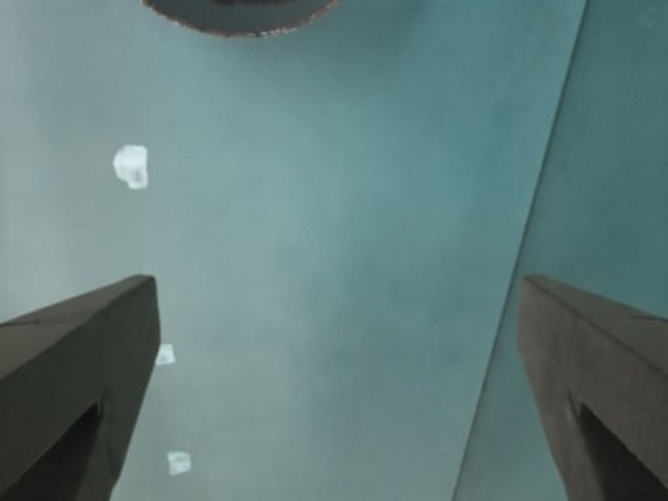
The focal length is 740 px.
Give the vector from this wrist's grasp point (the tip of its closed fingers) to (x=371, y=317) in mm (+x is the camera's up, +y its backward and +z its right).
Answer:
(-18, -205, 16)

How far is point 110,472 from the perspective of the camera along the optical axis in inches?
3.92

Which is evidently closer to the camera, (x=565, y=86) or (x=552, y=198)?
(x=565, y=86)

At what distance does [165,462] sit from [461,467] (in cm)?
15.8

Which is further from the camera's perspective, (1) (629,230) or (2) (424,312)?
(2) (424,312)

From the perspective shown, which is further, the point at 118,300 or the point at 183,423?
the point at 183,423

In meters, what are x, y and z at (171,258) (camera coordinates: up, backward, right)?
(-0.003, -0.303, -0.067)

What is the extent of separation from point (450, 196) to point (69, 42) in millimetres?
148

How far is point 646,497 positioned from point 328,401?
281 millimetres

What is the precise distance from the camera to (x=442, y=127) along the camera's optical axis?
0.883 ft

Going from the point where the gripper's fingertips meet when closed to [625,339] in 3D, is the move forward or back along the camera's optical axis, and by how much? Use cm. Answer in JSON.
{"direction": "back", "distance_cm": 3.9}

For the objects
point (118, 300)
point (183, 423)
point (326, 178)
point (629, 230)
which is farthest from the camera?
point (183, 423)

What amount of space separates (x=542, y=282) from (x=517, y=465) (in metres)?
0.316

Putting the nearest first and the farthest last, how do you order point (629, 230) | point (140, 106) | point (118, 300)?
point (118, 300), point (140, 106), point (629, 230)

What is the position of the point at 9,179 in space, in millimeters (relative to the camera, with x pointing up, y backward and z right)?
(27, -277, -122)

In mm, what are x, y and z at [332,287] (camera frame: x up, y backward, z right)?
(-16, -315, -1)

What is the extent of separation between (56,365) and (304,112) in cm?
19.2

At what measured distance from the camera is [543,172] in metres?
0.284

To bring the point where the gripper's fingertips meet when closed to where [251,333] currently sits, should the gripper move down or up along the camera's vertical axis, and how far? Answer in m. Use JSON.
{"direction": "down", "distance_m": 0.025}

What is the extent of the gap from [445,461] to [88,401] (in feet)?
1.081

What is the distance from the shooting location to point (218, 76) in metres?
0.254

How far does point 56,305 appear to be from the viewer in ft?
0.326

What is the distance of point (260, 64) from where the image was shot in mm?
252

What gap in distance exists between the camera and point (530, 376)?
0.115 m

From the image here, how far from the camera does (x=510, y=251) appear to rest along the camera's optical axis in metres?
0.305

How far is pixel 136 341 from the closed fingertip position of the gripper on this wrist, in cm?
3.2

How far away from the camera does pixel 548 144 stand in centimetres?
27.5
